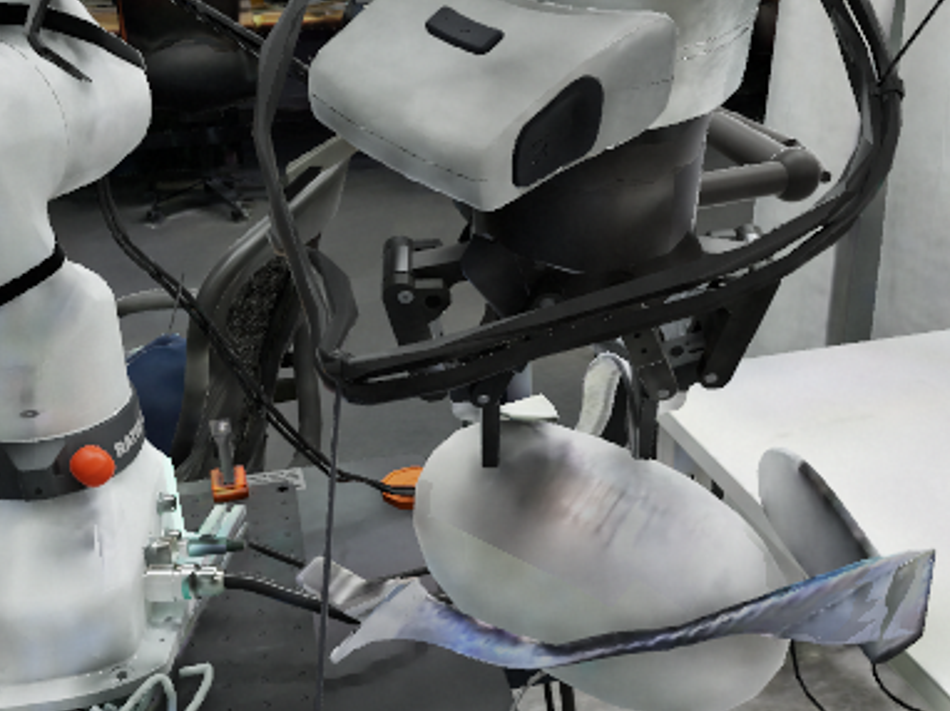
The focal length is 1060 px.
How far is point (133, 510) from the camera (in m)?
0.718
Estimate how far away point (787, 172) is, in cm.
75.4
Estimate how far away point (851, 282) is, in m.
1.608
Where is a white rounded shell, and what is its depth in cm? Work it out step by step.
Position in the image: (590, 525)
Edge pixels: (415, 498), (929, 584)
Apparent span = sqrt((929 - 415)^2 + (584 - 498)^2) = 521 px
Real span: about 20.0 cm
Distance = focal length * real span / apparent span = 1060 * 20.0 / 521 = 40.7 cm
